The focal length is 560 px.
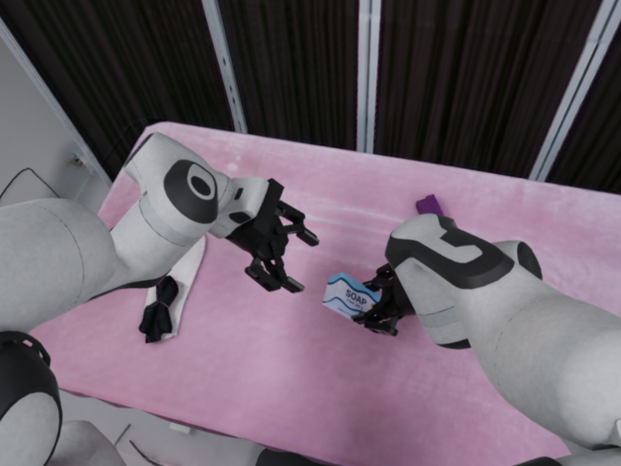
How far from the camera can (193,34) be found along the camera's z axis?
181.1cm

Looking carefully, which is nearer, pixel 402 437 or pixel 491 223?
pixel 402 437

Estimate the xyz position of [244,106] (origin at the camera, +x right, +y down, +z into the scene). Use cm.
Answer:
(-24.9, -47.4, 210.9)

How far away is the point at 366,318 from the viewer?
94.8cm

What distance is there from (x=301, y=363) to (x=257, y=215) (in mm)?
418

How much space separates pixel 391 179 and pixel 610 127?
2.467 feet

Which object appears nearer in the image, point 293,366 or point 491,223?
point 293,366

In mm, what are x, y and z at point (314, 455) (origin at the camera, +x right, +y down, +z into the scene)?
(7, 404, 1018)

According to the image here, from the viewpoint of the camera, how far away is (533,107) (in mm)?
1672

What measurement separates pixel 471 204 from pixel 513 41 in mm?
515

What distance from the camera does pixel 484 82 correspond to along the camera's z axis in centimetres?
161.0

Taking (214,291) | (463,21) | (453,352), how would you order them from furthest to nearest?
(463,21) → (214,291) → (453,352)

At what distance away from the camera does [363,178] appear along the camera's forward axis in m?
1.334

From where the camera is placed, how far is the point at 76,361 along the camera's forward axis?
114.5 cm

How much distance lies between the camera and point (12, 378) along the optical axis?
1.266 feet

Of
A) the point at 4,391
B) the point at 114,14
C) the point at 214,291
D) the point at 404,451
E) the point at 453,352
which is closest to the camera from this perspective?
the point at 4,391

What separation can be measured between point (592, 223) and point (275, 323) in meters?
0.723

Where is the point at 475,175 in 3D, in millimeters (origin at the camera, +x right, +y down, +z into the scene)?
(386, -134, 1317)

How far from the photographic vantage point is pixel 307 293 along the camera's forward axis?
1.188 m

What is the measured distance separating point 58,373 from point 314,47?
3.635 feet

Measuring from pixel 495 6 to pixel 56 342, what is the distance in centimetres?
128.9

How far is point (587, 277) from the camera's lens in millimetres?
1162

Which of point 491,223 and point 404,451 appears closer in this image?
point 404,451
